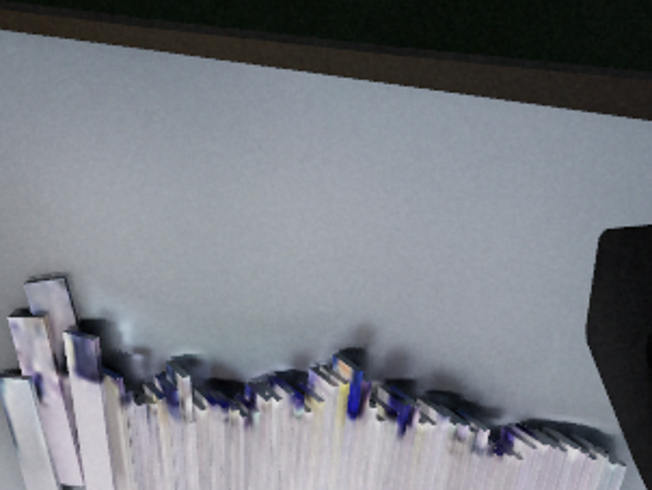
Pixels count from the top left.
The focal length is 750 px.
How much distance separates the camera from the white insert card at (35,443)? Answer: Maybe 32.1 cm.
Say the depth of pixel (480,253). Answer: 30.5 cm, roughly.
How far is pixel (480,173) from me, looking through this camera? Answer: Roughly 29.4 cm from the viewpoint.
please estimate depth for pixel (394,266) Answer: Estimated at 30.6 cm.
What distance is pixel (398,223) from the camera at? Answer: Close to 30.0 cm.
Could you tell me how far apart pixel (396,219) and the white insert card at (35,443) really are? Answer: ~18.2 cm
